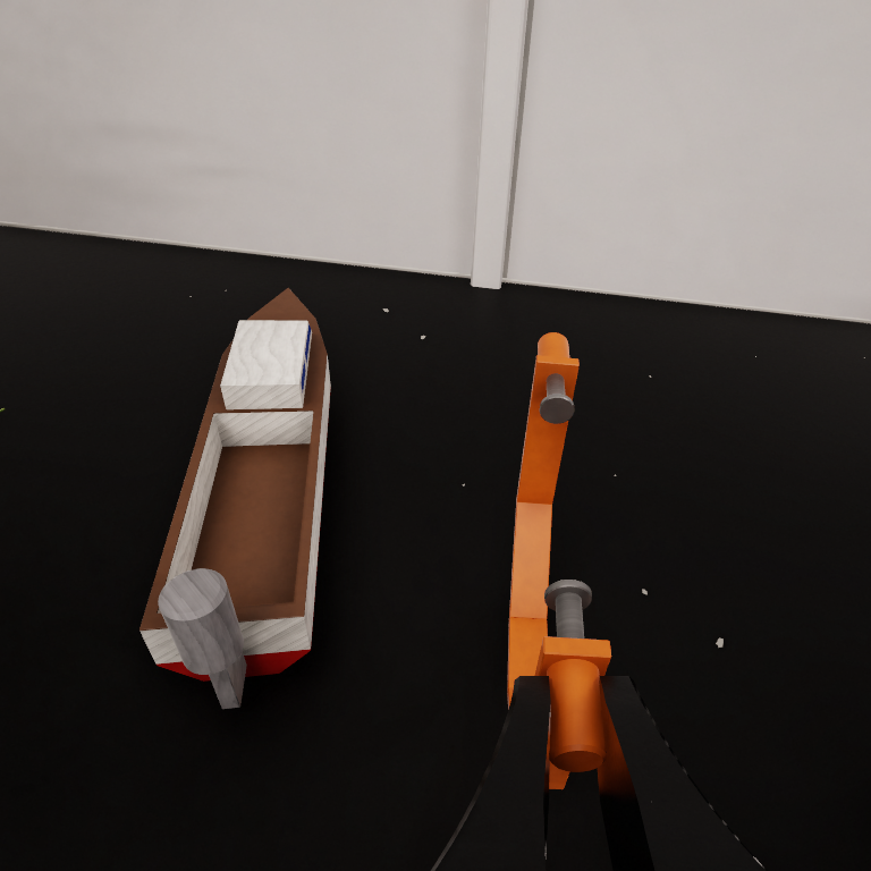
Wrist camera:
- How far should the hand move laterally to line up with the boat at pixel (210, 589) (cm)?
- left 10.1 centimeters
- By how much should the gripper move forward to bring its tips level with the boat (cm)?
- 5.3 centimeters
